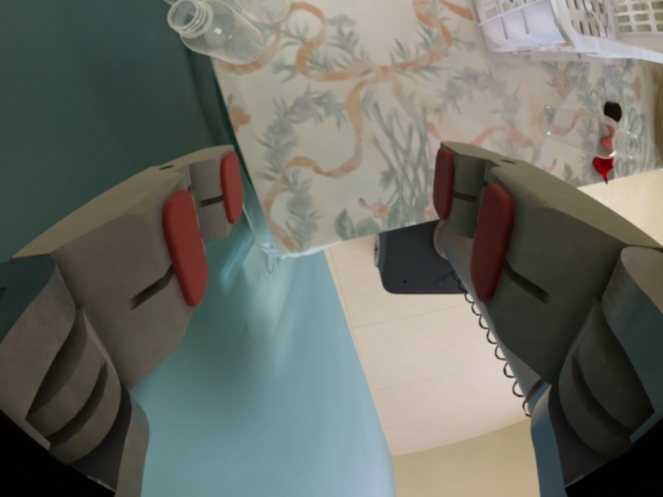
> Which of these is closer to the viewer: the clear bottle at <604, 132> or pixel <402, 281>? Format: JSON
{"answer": "clear bottle at <604, 132>"}
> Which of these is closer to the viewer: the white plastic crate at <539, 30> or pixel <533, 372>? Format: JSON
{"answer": "white plastic crate at <539, 30>"}
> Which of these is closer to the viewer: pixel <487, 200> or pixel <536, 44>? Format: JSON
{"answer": "pixel <487, 200>"}
